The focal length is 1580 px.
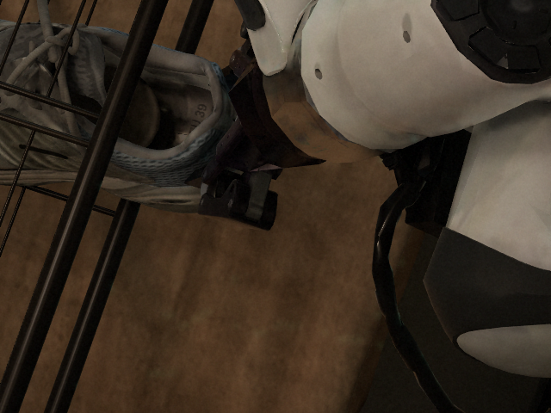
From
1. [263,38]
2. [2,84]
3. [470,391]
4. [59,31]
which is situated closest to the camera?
[263,38]

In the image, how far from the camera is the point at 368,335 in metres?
1.154

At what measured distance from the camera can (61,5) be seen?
1.199 m

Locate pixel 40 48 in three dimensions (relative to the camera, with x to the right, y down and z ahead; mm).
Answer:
(-137, -92, 918)

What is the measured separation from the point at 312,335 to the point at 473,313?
447 millimetres

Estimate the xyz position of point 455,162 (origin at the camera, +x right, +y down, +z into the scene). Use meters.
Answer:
(0.097, -0.024, 0.847)

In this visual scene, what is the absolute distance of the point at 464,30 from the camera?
2.167 ft

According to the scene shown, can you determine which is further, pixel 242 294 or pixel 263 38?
pixel 242 294

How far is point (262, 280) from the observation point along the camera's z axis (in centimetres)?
116.1

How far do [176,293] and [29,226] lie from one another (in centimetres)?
11.9

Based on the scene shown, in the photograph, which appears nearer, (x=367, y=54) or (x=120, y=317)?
(x=367, y=54)

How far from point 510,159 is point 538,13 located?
81mm

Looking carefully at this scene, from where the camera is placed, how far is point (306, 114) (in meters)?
0.775

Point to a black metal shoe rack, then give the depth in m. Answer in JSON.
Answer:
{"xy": [79, 352], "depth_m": 1.004}

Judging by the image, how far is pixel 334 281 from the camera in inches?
45.66

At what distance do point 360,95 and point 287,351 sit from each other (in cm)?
45.3

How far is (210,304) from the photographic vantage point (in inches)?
45.51

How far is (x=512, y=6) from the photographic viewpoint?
666 mm
